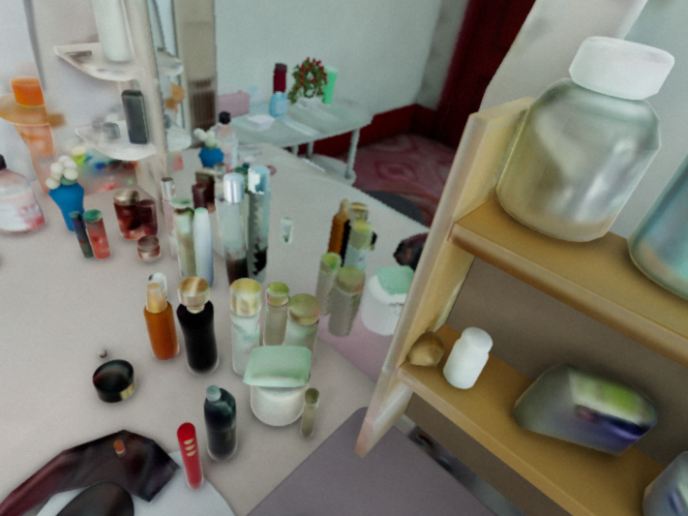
The orange cosmetic bottle seen at [161, 350] lies at roughly 590mm from the camera.
The distance between the lens and point [684, 207] is 227mm.
Of point [148, 311] and point [602, 63], the one farther from the camera is point [148, 311].
